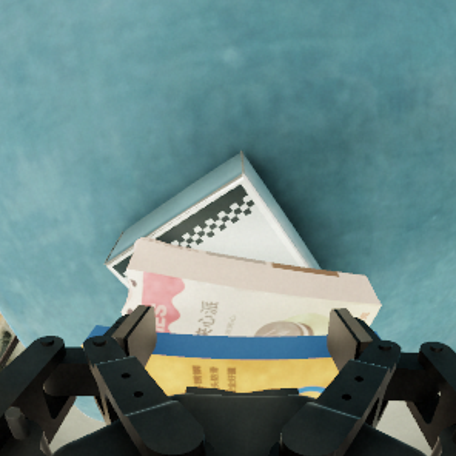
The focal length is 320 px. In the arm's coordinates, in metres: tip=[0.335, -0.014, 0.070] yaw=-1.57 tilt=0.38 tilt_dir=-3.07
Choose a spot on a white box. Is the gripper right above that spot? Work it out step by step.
White box: pixel (238, 216)
Where the gripper would land: (240, 246)
Gap right in the picture ≈ -0.002 m
Gap up in the picture ≈ 0.022 m
Picture right, in the arm's axes = (cos(yaw), sin(yaw)) = (cos(-1.57), sin(-1.57)) = (0.001, -1.000)
Picture up, in the arm's axes = (-sin(yaw), cos(yaw)) = (1.000, 0.001)
Move = gap right · picture right + gap up · picture up = -0.002 · (0.001, -1.000) + 0.022 · (1.000, 0.001) = (0.022, 0.002) m
Target = tip + move = (0.335, -0.014) + (0.022, 0.002) = (0.357, -0.012) m
Length of the move = √(0.022² + 0.002²) = 0.022 m
Lined up (within 0.02 m)? 0.022 ≥ 0.02, so no
